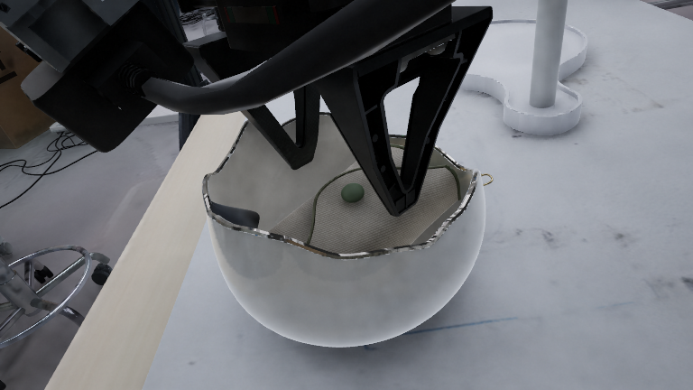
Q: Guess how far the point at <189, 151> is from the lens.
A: approx. 18.0 inches
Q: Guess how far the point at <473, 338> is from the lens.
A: approx. 8.1 inches
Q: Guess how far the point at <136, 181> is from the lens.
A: approx. 67.0 inches
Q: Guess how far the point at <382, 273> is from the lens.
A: approx. 6.0 inches
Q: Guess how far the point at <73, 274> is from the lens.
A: approx. 51.1 inches
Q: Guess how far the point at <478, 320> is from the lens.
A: approx. 8.3 inches
